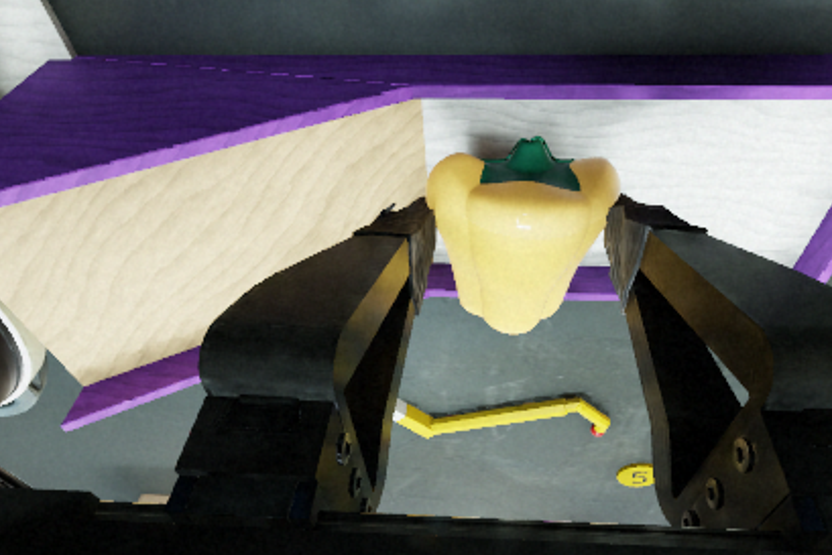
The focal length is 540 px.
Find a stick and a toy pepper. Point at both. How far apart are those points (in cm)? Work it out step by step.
Stick: pixel (601, 421), depth ≈ 26.5 cm
Toy pepper: pixel (489, 234), depth ≈ 12.6 cm
Difference across the image ≈ 8.9 cm
Depth difference = 26.5 - 12.6 = 13.9 cm
Straight-line distance = √(difference across the image² + depth difference²) = √(8.9² + 13.9²) = 16.5 cm
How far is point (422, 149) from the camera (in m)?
0.160
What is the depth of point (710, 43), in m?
0.138
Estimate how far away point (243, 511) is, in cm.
6.8
